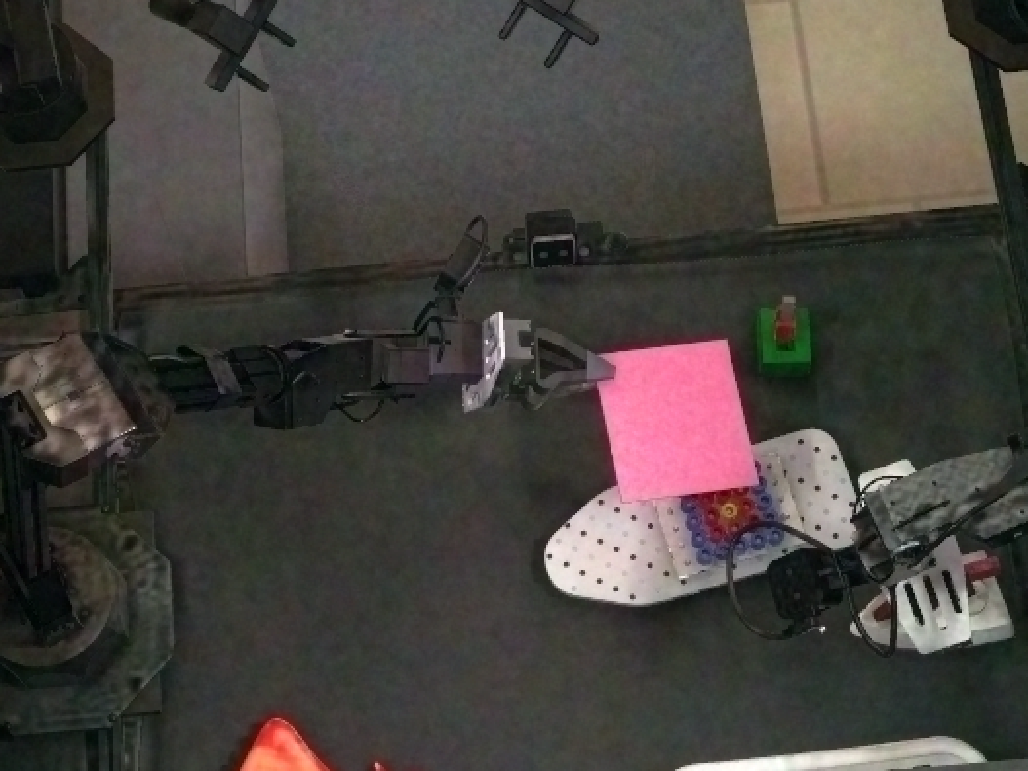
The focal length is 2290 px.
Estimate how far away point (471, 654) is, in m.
2.02
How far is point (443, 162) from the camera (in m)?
3.04
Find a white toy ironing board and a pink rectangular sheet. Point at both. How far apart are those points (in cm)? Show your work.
White toy ironing board: at (617, 537), depth ≈ 202.0 cm
Pink rectangular sheet: at (666, 455), depth ≈ 192.3 cm
Offset across the image ≈ 8.3 cm
Depth offset = 202.0 - 192.3 = 9.7 cm
Total distance = √(offset across the image² + depth offset²) = √(8.3² + 9.7²) = 12.8 cm
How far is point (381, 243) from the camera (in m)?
3.00
